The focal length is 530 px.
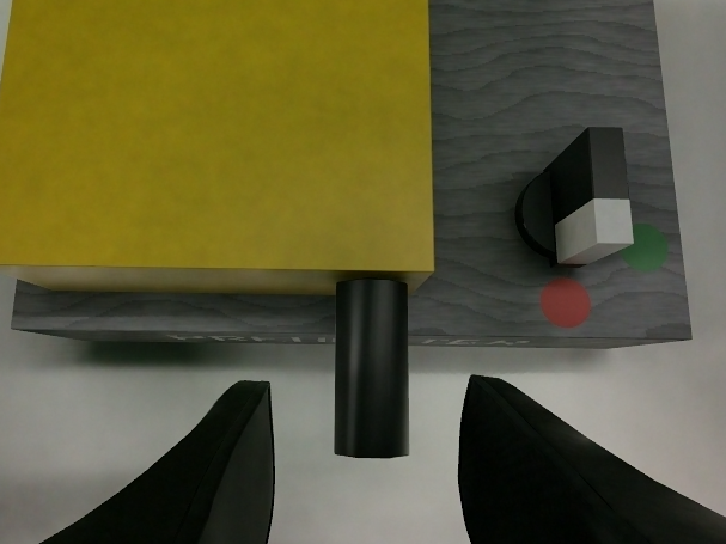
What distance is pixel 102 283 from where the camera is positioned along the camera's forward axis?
0.122m

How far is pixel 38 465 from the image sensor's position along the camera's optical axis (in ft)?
0.534

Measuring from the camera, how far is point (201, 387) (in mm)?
171

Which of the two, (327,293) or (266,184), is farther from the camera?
(327,293)

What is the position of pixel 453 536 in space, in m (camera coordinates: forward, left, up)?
(0.168, -0.028, -0.082)

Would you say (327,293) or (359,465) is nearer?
(327,293)

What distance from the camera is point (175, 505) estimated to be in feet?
0.176

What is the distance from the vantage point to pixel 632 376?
7.15 inches

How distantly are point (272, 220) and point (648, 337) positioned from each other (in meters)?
0.101

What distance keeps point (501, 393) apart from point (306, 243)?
4.7cm

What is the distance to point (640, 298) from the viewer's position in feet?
0.467

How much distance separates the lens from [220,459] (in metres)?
0.062

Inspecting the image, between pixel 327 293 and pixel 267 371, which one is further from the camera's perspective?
pixel 267 371

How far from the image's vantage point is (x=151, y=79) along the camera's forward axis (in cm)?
11.1

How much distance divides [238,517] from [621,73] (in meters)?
0.152

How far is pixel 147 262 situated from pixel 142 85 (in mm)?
39

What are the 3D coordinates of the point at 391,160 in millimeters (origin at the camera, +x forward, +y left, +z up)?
(111, -6, 23)
